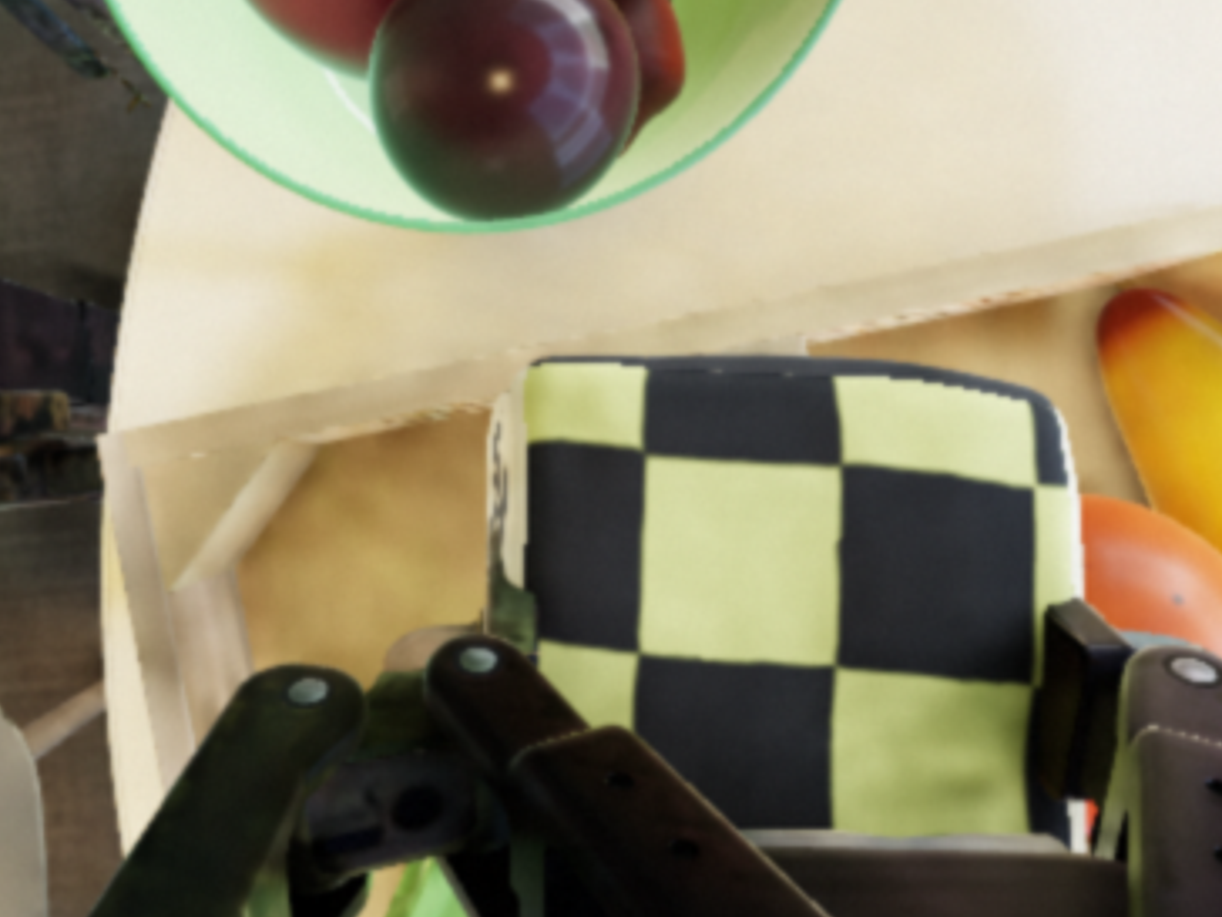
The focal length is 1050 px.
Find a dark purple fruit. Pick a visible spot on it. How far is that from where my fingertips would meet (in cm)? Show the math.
Where the fingertips would meet: at (738, 572), depth ≈ 16.8 cm
Dark purple fruit: at (491, 129), depth ≈ 19.4 cm
Forward = object depth - fingertip depth = 19.4 - 16.8 = 2.6 cm
Right of the fingertips ≈ -3.9 cm
Down from the fingertips ≈ -7.9 cm
Straight-line distance = √(forward² + right² + down²) = √(2.6² + (-3.9)² + (-7.9)²) = 9.2 cm
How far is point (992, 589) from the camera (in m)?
0.133
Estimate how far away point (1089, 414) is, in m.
0.262
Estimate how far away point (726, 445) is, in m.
0.135
